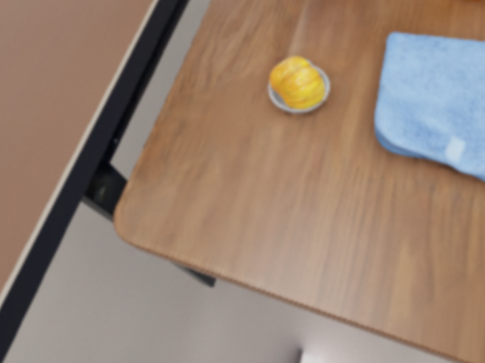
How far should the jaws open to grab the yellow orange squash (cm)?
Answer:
5.8 cm.
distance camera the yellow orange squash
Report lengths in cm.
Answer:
37.7 cm.
